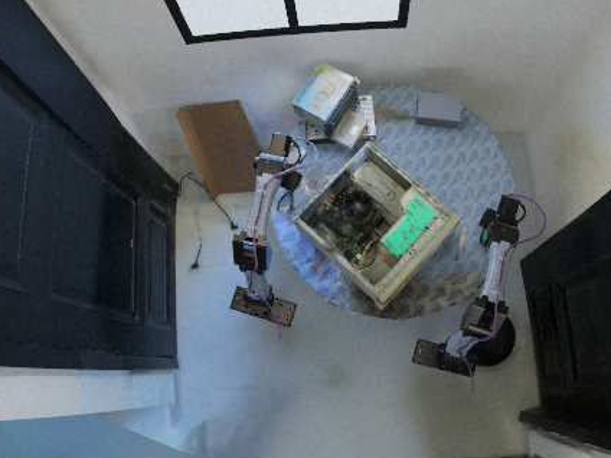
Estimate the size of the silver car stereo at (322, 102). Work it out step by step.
Real size ~ 20.8 cm
Endpoints: (309, 122), (343, 72)
Apparent size = sqrt((343 - 309)**2 + (122 - 72)**2) = 60 px
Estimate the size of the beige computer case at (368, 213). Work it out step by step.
Real size ~ 39.2 cm
Endpoints: (331, 179), (422, 264)
Apparent size = sqrt((422 - 331)**2 + (264 - 179)**2) = 125 px
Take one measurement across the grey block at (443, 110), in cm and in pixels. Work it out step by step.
Real size ~ 15.7 cm
Endpoints: (416, 107), (461, 112)
Apparent size = sqrt((461 - 416)**2 + (112 - 107)**2) = 45 px
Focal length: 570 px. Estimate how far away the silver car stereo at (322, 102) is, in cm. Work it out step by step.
Distance from the camera = focal length * real size / apparent size = 570 * 20.8 / 60 = 197.6 cm
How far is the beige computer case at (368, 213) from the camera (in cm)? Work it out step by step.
Distance from the camera = focal length * real size / apparent size = 570 * 39.2 / 125 = 178.8 cm
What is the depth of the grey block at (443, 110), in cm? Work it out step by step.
Distance from the camera = focal length * real size / apparent size = 570 * 15.7 / 45 = 198.9 cm
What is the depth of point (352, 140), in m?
1.94
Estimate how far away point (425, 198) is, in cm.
176.0
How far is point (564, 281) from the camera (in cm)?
191.6
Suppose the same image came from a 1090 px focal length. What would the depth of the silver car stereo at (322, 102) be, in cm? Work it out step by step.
Distance from the camera = focal length * real size / apparent size = 1090 * 20.8 / 60 = 377.9 cm
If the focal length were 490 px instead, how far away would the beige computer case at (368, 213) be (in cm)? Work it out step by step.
Distance from the camera = focal length * real size / apparent size = 490 * 39.2 / 125 = 153.7 cm
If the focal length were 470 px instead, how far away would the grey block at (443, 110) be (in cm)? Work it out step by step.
Distance from the camera = focal length * real size / apparent size = 470 * 15.7 / 45 = 164.0 cm
